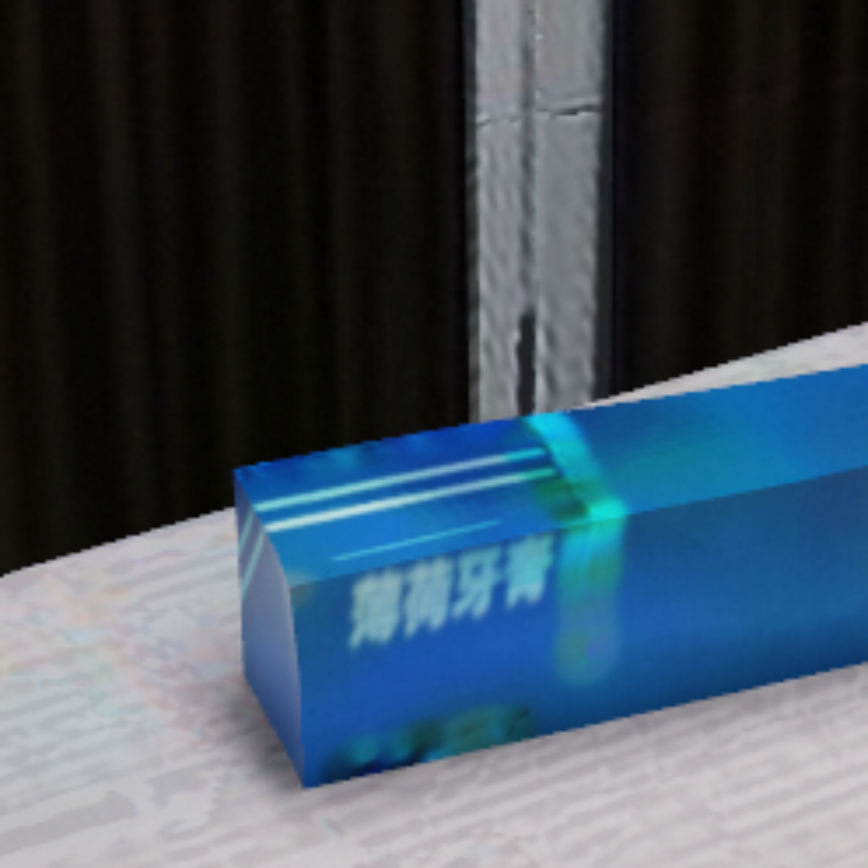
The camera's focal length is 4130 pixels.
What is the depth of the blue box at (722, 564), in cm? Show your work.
Physical span ≈ 6.3 cm
Endpoints: (688, 392), (748, 689)
Span in the image = √((748 - 688)² + (689 - 392)²) = 303 px
Depth = focal length × physical span / span in the image = 4130 × 6.3 / 303 = 85.9 cm
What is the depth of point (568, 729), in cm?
84.6
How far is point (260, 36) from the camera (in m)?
1.257
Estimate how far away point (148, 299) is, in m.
1.260
